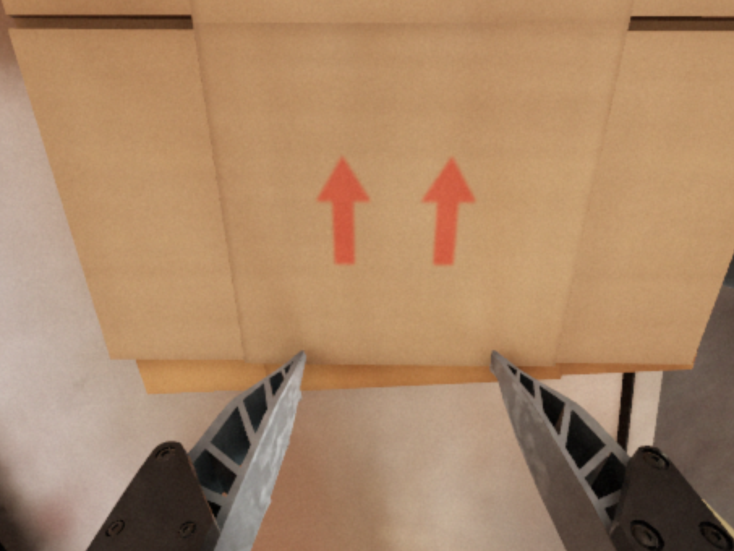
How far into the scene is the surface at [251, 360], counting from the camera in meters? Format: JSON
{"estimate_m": 0.150}

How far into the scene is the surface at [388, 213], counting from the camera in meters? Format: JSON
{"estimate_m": 0.129}

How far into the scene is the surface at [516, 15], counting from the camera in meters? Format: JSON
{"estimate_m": 0.110}

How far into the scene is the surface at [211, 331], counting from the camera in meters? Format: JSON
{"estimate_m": 0.147}

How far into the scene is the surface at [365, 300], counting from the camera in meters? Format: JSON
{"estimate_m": 0.140}

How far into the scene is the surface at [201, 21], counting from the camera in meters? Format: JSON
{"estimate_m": 0.116}

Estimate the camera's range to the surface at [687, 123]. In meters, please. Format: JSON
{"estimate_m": 0.116}

